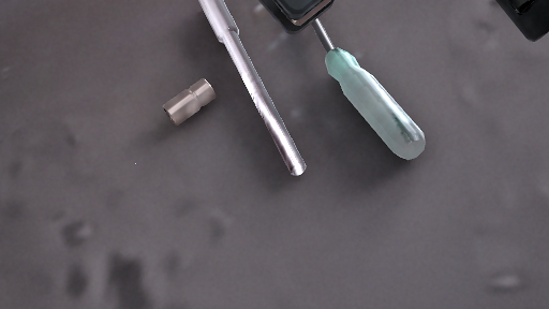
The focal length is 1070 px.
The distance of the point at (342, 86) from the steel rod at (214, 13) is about 3.6 inches.
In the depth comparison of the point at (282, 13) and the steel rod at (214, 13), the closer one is the point at (282, 13).
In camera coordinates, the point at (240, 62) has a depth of 21.0 inches.
